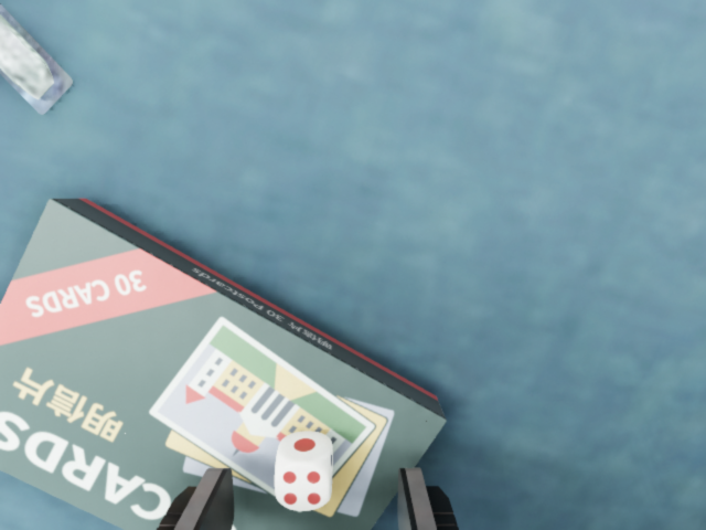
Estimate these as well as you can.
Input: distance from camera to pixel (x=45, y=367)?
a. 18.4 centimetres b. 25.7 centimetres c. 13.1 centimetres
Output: c
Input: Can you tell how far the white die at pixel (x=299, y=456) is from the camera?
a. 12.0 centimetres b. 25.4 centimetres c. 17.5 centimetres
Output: a
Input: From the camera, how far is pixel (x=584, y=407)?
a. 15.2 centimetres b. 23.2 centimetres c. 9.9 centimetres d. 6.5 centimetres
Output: a
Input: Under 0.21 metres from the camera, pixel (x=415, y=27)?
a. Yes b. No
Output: a
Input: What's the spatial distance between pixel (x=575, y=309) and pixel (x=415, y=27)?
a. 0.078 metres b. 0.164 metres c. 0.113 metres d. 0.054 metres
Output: c
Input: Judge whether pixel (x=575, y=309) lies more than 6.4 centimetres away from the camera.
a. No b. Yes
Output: b
